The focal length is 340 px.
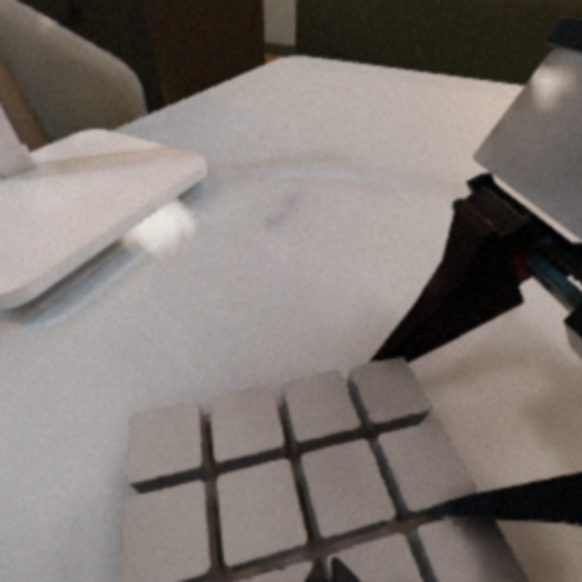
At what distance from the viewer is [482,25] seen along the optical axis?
3.728 feet

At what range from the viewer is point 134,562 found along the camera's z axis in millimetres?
107

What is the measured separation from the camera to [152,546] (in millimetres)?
110

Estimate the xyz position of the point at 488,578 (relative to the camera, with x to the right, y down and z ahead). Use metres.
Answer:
(0.061, 0.090, 0.106)

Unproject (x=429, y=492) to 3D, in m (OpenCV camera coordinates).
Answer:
(0.049, 0.073, 0.122)

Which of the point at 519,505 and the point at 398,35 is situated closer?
the point at 519,505

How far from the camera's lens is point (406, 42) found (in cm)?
125.6

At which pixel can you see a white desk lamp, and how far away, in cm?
[19,236], 23.5 cm

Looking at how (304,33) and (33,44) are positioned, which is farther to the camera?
(304,33)

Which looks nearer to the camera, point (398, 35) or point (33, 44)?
point (33, 44)

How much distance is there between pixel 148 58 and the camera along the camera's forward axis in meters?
0.95

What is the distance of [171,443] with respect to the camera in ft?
0.43

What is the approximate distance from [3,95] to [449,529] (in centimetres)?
70.3

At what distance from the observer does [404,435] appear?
137 millimetres

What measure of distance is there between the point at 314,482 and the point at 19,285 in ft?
0.66

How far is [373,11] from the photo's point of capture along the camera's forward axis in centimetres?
124.6

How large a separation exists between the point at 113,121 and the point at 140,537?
2.021 feet

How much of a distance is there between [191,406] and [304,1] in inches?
64.90
